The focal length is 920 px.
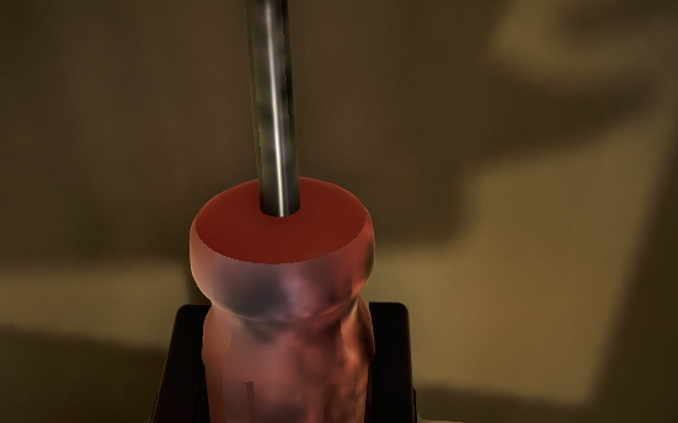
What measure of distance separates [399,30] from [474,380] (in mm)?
78

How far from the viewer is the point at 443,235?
184 mm

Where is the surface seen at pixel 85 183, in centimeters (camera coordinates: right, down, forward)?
(-4.9, -0.5, 17.8)

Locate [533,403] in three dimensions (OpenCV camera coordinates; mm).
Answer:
(42, 42, 200)

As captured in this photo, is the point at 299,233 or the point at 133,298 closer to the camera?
the point at 299,233

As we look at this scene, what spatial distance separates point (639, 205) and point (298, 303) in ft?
0.280

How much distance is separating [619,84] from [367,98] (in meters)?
0.048

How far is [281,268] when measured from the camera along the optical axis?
0.420ft

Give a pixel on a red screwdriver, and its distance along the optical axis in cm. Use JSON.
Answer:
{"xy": [282, 255], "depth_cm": 12.9}

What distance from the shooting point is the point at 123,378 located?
7.69 inches

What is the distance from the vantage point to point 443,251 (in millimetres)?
186

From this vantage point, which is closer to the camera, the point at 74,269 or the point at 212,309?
the point at 212,309

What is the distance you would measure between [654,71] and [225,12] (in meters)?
0.081

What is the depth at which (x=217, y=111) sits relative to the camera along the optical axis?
17.3 cm

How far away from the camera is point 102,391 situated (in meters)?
0.196

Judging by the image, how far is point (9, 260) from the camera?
0.604ft

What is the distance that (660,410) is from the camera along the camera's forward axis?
202 mm

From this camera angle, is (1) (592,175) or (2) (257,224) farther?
(1) (592,175)
